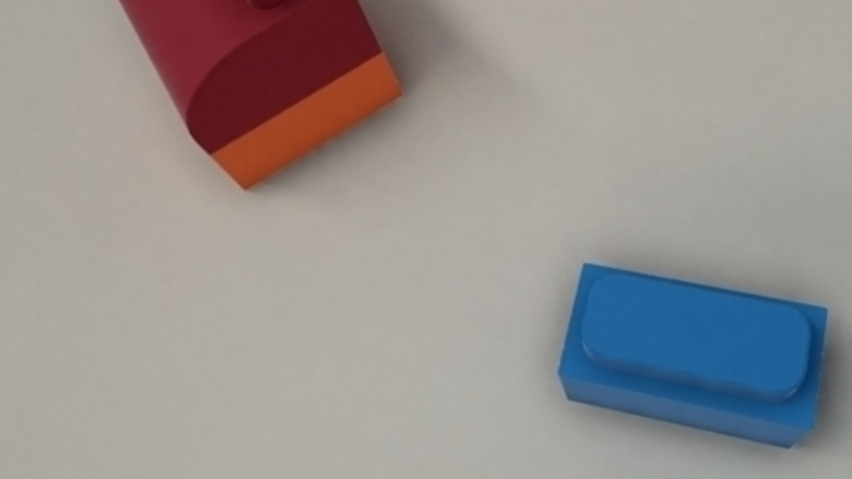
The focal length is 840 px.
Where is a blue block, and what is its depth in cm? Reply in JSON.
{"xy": [742, 388], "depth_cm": 9.7}
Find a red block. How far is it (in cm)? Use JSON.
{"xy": [234, 44], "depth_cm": 11.3}
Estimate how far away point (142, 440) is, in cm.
12.5
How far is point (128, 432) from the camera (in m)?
0.125
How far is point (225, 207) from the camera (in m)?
0.138
